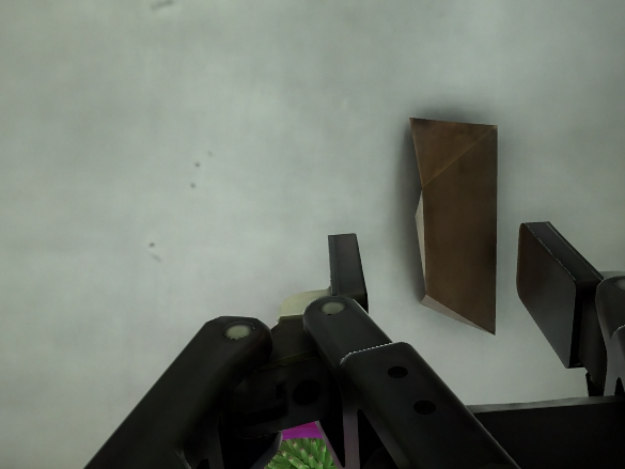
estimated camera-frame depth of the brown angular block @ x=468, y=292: 186 mm
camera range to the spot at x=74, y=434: 233 mm
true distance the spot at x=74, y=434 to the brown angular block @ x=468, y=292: 152 mm
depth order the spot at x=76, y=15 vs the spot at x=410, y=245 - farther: the spot at x=410, y=245
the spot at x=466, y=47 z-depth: 181 mm
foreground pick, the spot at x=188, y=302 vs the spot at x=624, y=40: the spot at x=624, y=40
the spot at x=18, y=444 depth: 235 mm
